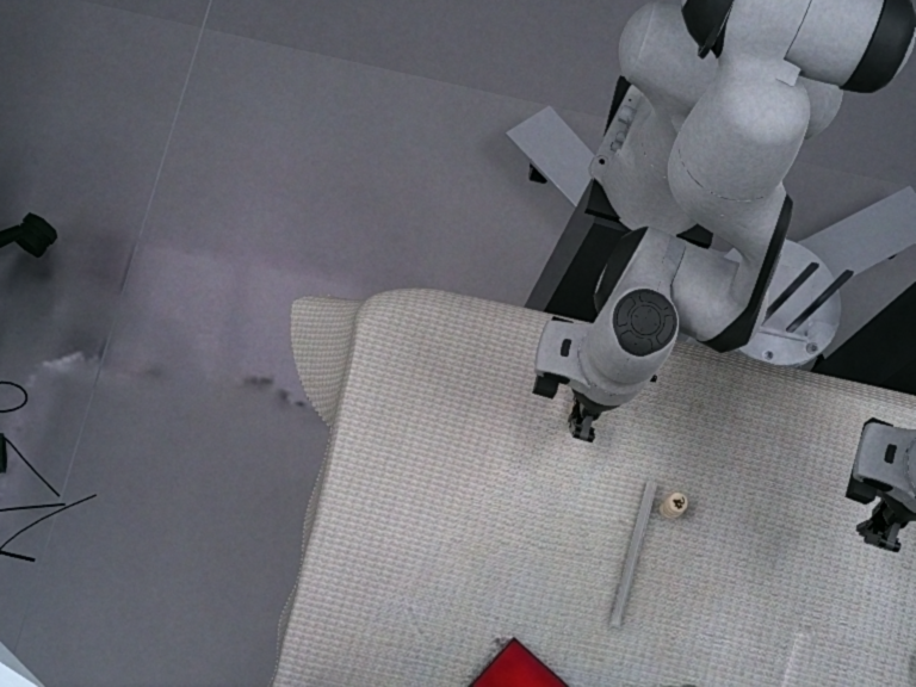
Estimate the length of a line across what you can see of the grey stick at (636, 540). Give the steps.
Physical size ≈ 18.6 cm
Edges: (614, 626), (652, 482)
Size in the image = sqrt((652 - 614)^2 + (626 - 482)^2) = 149 px
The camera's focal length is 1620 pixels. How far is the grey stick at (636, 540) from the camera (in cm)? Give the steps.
Distance from the camera = focal length * physical size / size in the image = 1620 * 18.6 / 149 = 202.2 cm
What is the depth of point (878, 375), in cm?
241.2
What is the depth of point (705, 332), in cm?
177.8
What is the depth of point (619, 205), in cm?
210.7
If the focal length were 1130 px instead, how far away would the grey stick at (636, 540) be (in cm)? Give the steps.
Distance from the camera = focal length * physical size / size in the image = 1130 * 18.6 / 149 = 141.1 cm
